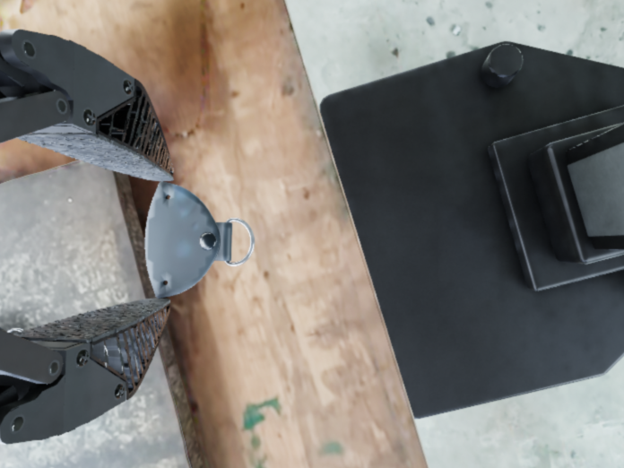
The nearer to the camera, of point (266, 464) and the riveted leather fob at (168, 239), is the riveted leather fob at (168, 239).
Point (365, 56) appears at a camera distance of 102.3cm.
In the comparison between point (70, 141) and point (229, 167), the closer to the camera is point (70, 141).
distance from the riveted leather fob at (168, 239) to point (266, 464) is roughly 13.9cm
The image puts point (508, 409) at a depth of 95.6cm.
Point (212, 284) has a depth from the camera of 24.2cm.
From point (229, 167) to point (365, 56) it is 89.1cm.
